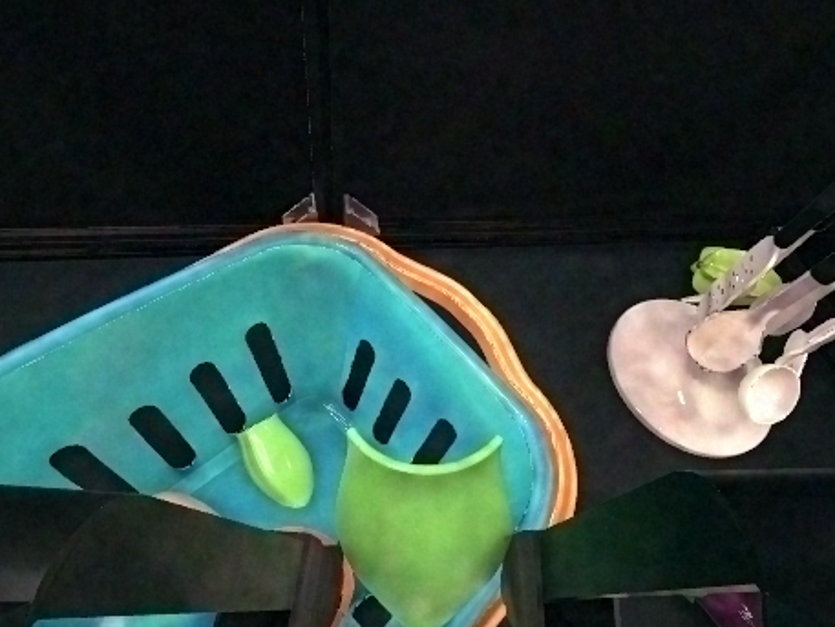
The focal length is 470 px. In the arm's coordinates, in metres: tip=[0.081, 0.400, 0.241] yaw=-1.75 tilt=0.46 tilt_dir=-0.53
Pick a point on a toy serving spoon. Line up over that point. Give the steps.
Toy serving spoon: at (704, 342)
Where the gripper would land: (376, 589)
Gap right in the picture ≈ 0.209 m
Gap up in the picture ≈ 0.144 m
Picture right, in the arm's axes = (cos(yaw), sin(yaw)) = (cos(-1.75), sin(-1.75)) = (-0.178, -0.984)
Picture up, in the arm's axes = (-sin(yaw), cos(yaw)) = (0.984, -0.178)
Move = gap right × picture right + gap up × picture up = 0.209 × (-0.178, -0.984) + 0.144 × (0.984, -0.178) = (0.104, -0.231) m
New position = tip + move = (0.081, 0.400) + (0.104, -0.231) = (0.185, 0.169) m
Distance to move = √(0.104² + (-0.231)²) = 0.253 m
Lined up already (within 0.02 m)? 0.253 ≥ 0.02, so no
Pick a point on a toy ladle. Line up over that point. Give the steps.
Toy ladle: at (781, 388)
Where the gripper would land: (376, 589)
Gap right in the picture ≈ 0.260 m
Gap up in the picture ≈ 0.117 m
Picture right, in the arm's axes = (cos(yaw), sin(yaw)) = (cos(-1.75), sin(-1.75)) = (-0.178, -0.984)
Picture up, in the arm's axes = (-sin(yaw), cos(yaw)) = (0.984, -0.178)
Move = gap right × picture right + gap up × picture up = 0.260 × (-0.178, -0.984) + 0.117 × (0.984, -0.178) = (0.069, -0.277) m
New position = tip + move = (0.081, 0.400) + (0.069, -0.277) = (0.150, 0.123) m
Distance to move = √(0.069² + (-0.277)²) = 0.285 m
Lined up already (within 0.02 m)? 0.285 ≥ 0.02, so no
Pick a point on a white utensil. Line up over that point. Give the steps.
White utensil: at (744, 275)
Where the gripper would land: (376, 589)
Gap right in the picture ≈ 0.209 m
Gap up in the picture ≈ 0.166 m
Picture right, in the arm's axes = (cos(yaw), sin(yaw)) = (cos(-1.75), sin(-1.75)) = (-0.178, -0.984)
Picture up, in the arm's axes = (-sin(yaw), cos(yaw)) = (0.984, -0.178)
Move = gap right × picture right + gap up × picture up = 0.209 × (-0.178, -0.984) + 0.166 × (0.984, -0.178) = (0.126, -0.235) m
New position = tip + move = (0.081, 0.400) + (0.126, -0.235) = (0.207, 0.165) m
Distance to move = √(0.126² + (-0.235)²) = 0.267 m
Lined up already (within 0.02 m)? 0.267 ≥ 0.02, so no
